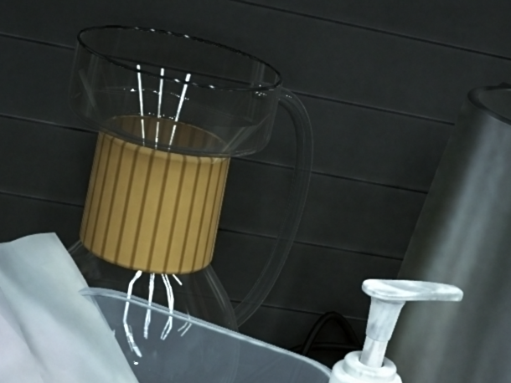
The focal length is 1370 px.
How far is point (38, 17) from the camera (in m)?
0.799
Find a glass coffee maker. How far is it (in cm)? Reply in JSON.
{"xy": [193, 98], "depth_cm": 70.4}
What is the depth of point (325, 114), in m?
0.858
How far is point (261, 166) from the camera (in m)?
0.864
